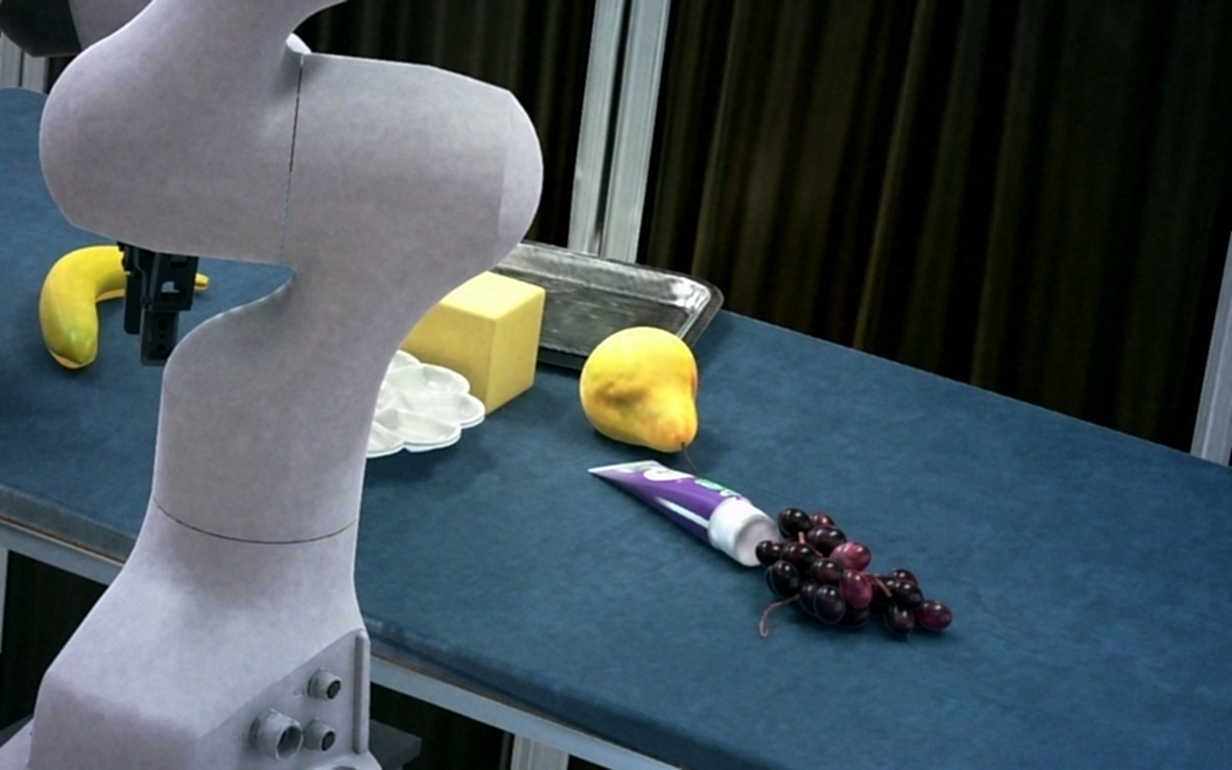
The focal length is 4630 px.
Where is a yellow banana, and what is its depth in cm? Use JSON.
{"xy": [99, 269], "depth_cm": 303.8}
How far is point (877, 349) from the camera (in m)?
3.329
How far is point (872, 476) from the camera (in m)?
2.955
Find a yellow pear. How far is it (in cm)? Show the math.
Pixel: (615, 397)
Edges: (638, 327), (639, 444)
Size in the image = sqrt((639 - 638)^2 + (444 - 327)^2) = 117 px
Physical size: about 7.5 cm
Depth = focal length * physical size / size in the image = 4630 * 7.5 / 117 = 296.8 cm
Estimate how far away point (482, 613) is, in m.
2.691
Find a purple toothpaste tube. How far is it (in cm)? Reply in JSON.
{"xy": [690, 512], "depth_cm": 281.6}
